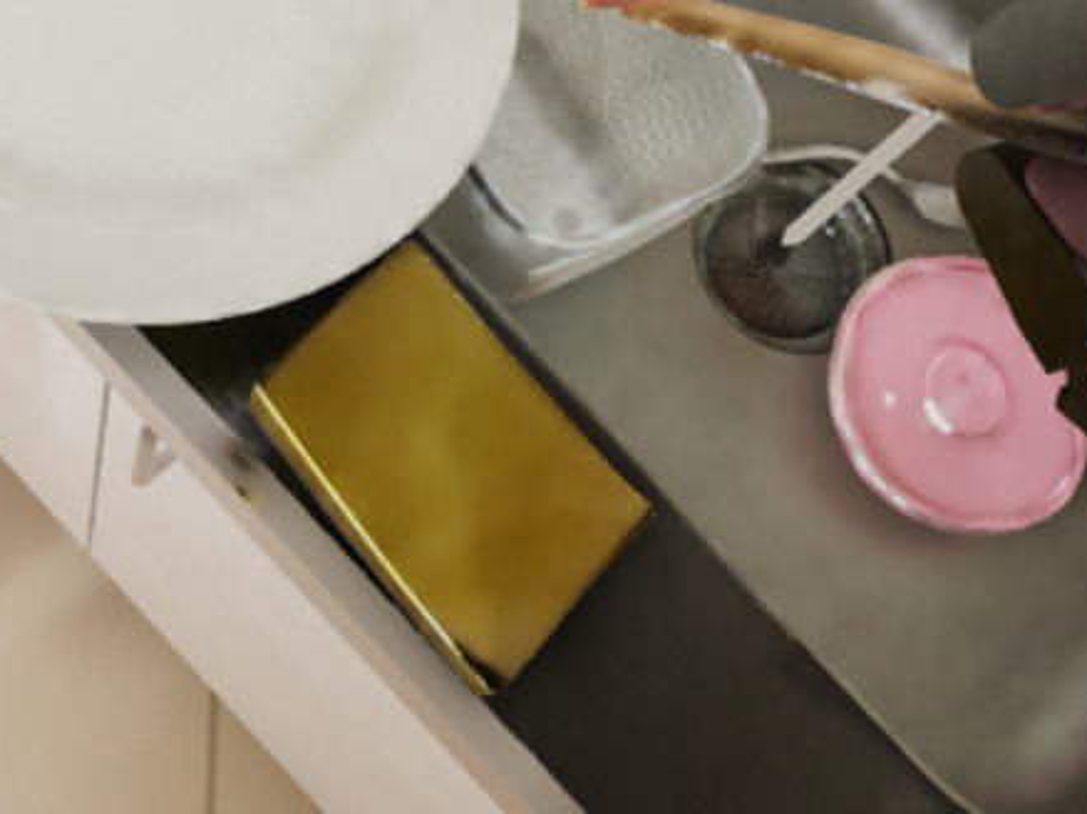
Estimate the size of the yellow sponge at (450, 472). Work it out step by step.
Actual size ~ 11.7 cm
Edge pixels: (315, 321), (570, 607)
Apparent size = sqrt((570 - 315)**2 + (607 - 321)**2) = 383 px
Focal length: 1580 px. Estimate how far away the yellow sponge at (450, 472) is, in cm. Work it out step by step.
Depth = focal length * actual size / apparent size = 1580 * 11.7 / 383 = 48.3 cm
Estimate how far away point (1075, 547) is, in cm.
65.3
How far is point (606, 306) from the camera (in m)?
0.65
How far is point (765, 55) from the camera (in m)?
0.44
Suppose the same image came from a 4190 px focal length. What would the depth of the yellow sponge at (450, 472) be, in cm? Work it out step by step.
Depth = focal length * actual size / apparent size = 4190 * 11.7 / 383 = 128.0 cm
